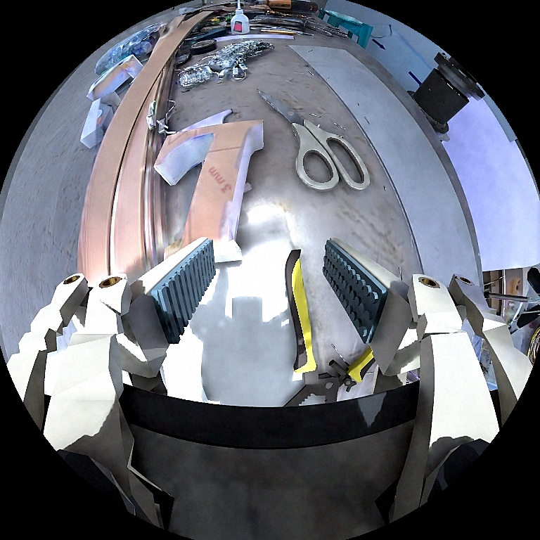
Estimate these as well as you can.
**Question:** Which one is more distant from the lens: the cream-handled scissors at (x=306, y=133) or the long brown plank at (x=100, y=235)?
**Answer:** The farther one is the cream-handled scissors.

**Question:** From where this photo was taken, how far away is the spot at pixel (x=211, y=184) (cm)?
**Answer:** About 12.9 cm.

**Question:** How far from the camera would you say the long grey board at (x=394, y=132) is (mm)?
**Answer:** Approximately 181 mm.

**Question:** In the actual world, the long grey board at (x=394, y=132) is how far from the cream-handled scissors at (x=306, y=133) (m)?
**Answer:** It comes to 0.142 m.

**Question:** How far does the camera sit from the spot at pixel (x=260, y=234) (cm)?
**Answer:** I'd say 16.9 cm.

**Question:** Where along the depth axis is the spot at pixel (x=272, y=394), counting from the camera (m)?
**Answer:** The depth is 0.159 m.

